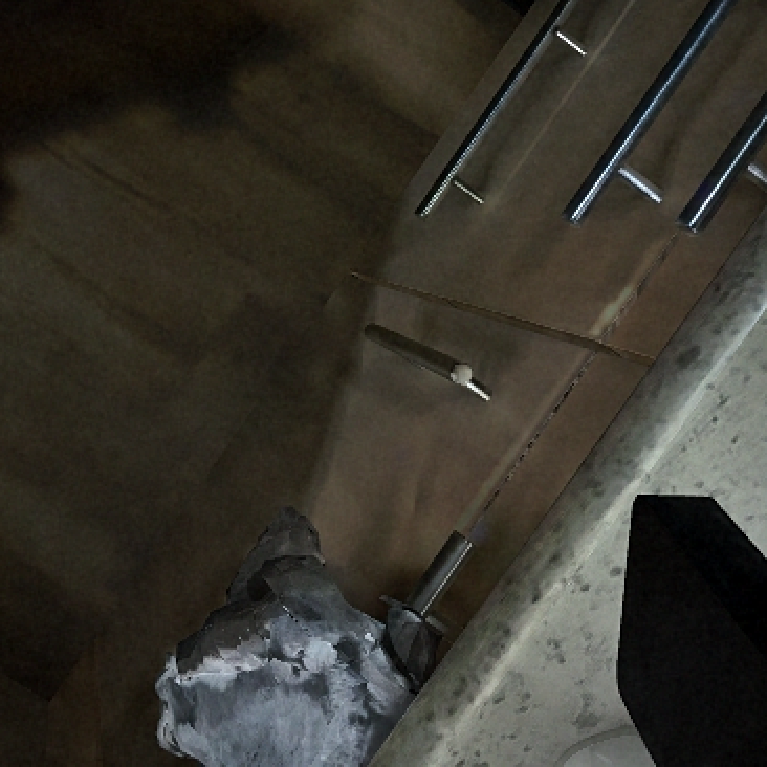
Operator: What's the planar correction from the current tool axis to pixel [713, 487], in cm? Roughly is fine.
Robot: 18cm to the right; 12cm down
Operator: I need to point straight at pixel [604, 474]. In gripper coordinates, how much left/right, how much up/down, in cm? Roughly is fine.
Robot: 15cm to the right; 12cm down
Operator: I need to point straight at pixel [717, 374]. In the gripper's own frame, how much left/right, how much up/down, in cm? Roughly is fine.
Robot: 18cm to the right; 8cm down
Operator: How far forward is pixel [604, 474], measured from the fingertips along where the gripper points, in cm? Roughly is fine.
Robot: 30cm
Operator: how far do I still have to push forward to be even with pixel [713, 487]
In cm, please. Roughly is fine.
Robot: 29cm
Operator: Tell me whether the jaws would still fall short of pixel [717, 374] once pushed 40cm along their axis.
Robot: no
